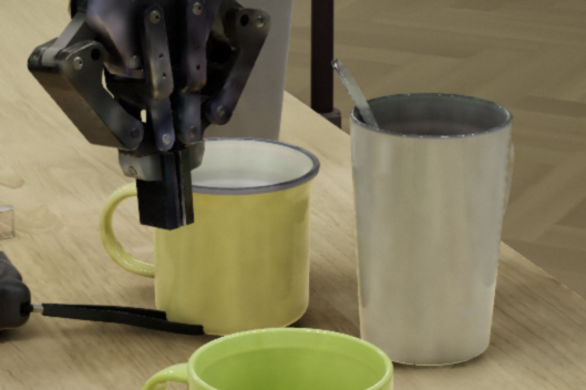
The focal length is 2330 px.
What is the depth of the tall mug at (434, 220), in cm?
125.9
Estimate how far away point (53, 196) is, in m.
1.487
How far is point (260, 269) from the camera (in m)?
1.241
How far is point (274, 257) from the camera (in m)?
1.243
